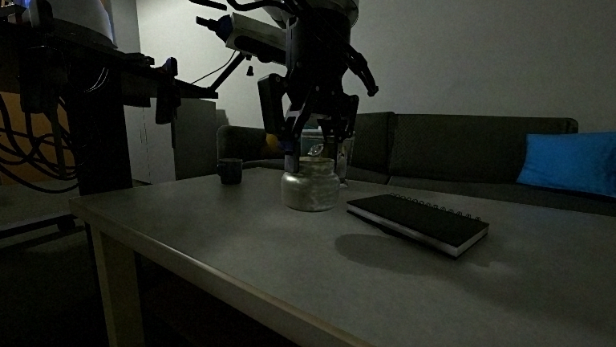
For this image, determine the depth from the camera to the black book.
340 millimeters
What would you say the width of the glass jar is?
72 millimeters
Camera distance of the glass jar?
226 millimeters
